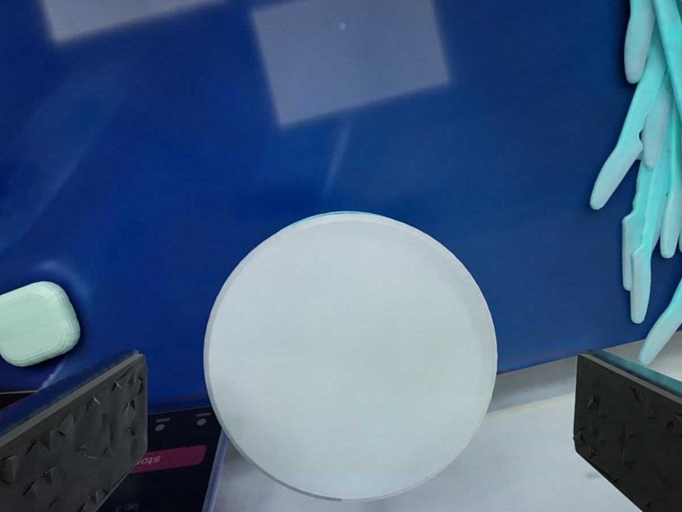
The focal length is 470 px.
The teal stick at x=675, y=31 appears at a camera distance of 25.3 centimetres.
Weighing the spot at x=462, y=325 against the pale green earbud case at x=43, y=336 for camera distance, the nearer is the spot at x=462, y=325.
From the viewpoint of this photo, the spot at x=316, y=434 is 12.9 centimetres away.
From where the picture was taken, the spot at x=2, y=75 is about 26.4 centimetres away.
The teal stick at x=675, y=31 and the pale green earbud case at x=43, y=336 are 38.2 centimetres apart.
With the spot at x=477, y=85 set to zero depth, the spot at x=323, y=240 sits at -14.4 centimetres.
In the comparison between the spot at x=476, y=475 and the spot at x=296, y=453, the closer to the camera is the spot at x=296, y=453.
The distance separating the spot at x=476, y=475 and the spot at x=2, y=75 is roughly 34.2 centimetres.
